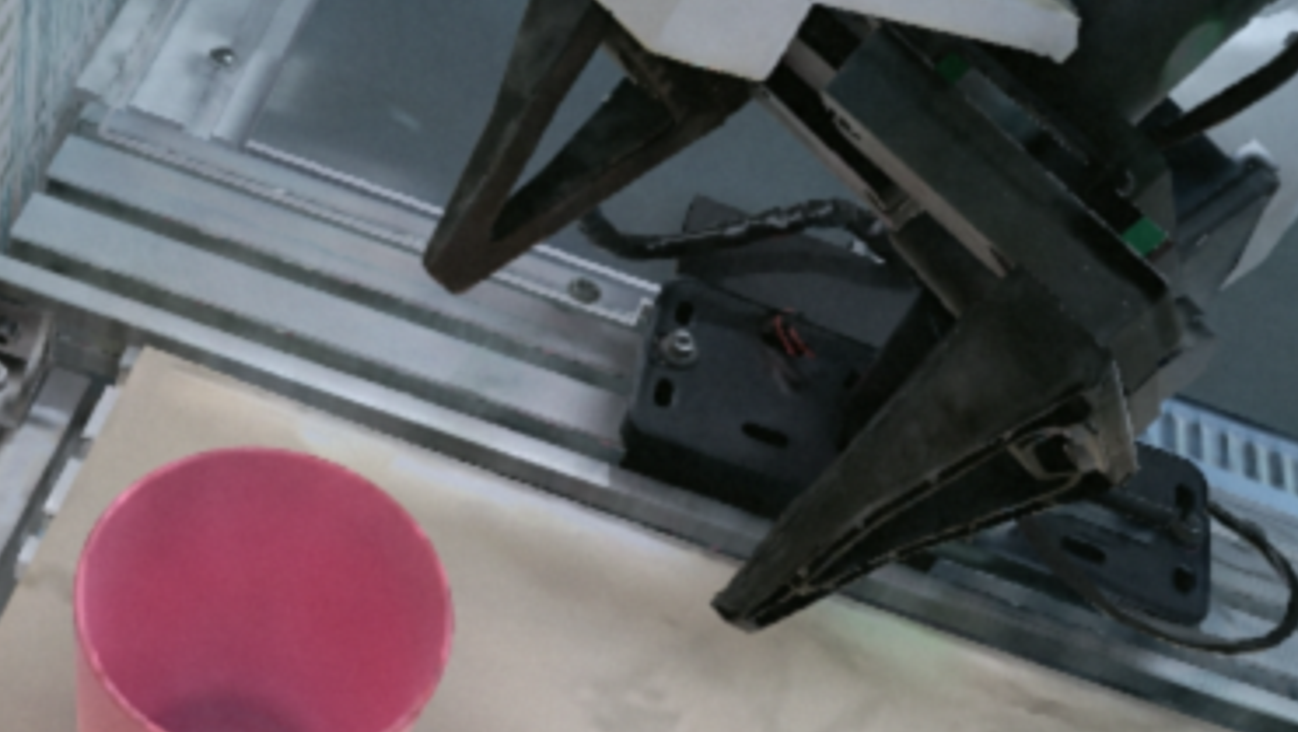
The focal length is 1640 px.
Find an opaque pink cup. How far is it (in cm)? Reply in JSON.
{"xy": [225, 590], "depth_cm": 40.4}
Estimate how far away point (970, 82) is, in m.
0.267
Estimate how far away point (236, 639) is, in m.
0.421
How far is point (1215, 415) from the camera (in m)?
0.615
